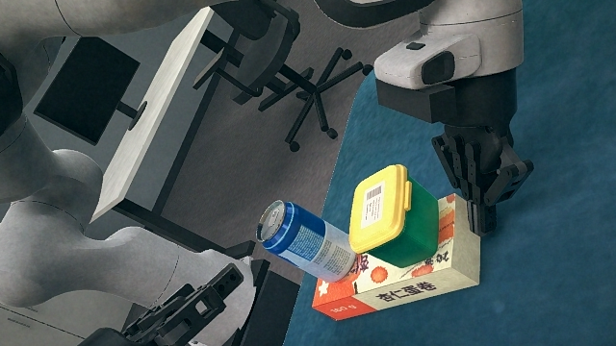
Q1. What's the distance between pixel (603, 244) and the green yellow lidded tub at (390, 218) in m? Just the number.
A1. 0.184

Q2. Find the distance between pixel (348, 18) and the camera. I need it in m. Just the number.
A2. 0.472

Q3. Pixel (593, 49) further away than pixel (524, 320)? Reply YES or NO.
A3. YES

